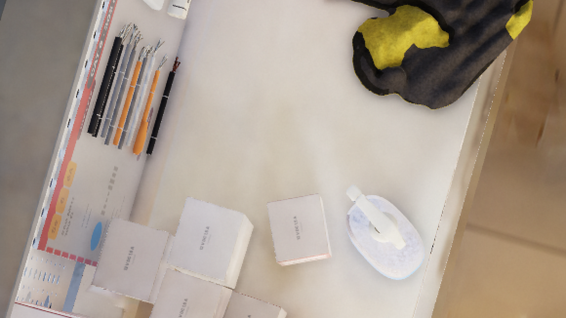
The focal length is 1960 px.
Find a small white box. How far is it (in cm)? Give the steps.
Pixel: (301, 239)
Endpoints: (272, 234), (326, 225)
Size in the image = sqrt((326 - 272)^2 + (234 - 225)^2) = 55 px
Real size: about 5.9 cm
Depth = focal length * real size / size in the image = 1960 * 5.9 / 55 = 210.3 cm
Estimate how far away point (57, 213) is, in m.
1.923
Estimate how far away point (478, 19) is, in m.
2.185
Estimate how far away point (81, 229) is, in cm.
202.6
